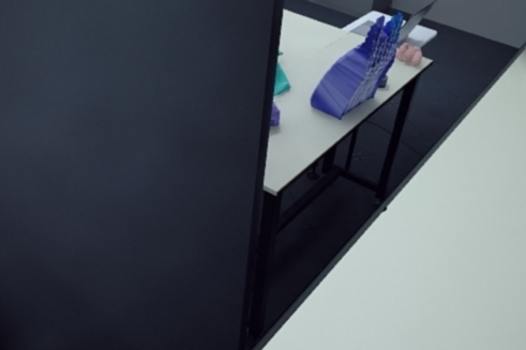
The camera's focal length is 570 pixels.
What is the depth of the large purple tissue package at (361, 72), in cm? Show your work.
Real span ≈ 35.6 cm
Edge pixels: (324, 112), (399, 33)
Apparent span = √((399 − 324)² + (112 − 33)²) = 109 px
Distance = focal length × real span / apparent span = 570 × 35.6 / 109 = 186.2 cm
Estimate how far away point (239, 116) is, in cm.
133.0
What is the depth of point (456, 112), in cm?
372.5
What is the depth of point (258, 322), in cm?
205.4
